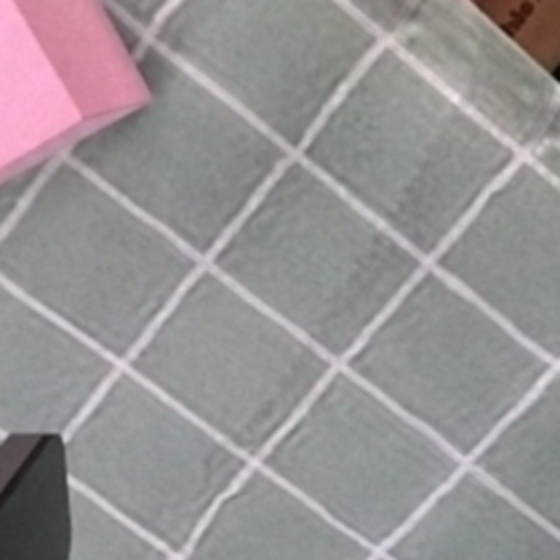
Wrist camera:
Check whether the distance from the camera to the spot at pixel <532, 188> exceeds 4.7 inches. Return a boolean.
true
Please compute the straight-line distance between the spot at pixel <269, 33> and the spot at pixel <412, 371>. Reply in plain English.
3.9 inches or so.
Determine the distance from the spot at pixel <92, 153> to the spot at pixel <106, 294>. Reply in plain English.
Roughly 1.5 inches in a straight line.
how far away is the spot at pixel <444, 381> from the camera in this shot
Reply in plain English.
Estimated at 10.6 inches.
Find the distance between the spot at pixel <412, 371> and the camera. Reply in plain English.
Close to 10.6 inches.
I want to know how far the spot at pixel <269, 33> is from the camera. Reply in plain English.
9.9 inches.
is the spot at pixel <106, 294> closer than 6 inches to the camera
Return a boolean.
false
